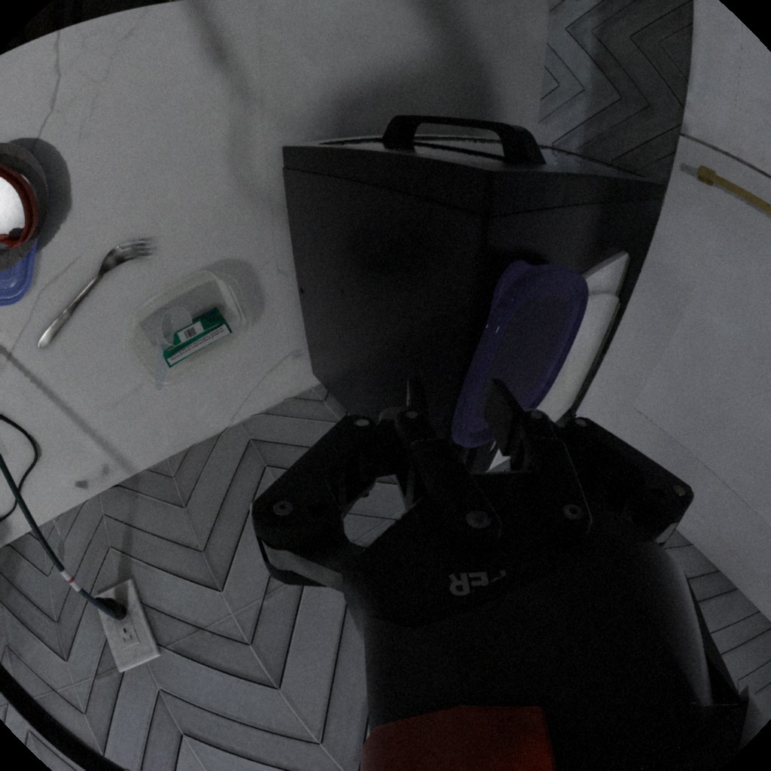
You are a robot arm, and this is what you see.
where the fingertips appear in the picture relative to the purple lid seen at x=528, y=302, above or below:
Below
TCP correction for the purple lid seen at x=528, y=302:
Right 7.2 centimetres, up 3.2 centimetres
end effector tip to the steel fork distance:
40.3 centimetres
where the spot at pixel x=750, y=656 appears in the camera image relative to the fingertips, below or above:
Below
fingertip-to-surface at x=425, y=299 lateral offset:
Left 0.3 centimetres
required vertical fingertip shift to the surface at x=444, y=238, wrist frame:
Up 7.5 centimetres
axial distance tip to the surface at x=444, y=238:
8.5 centimetres
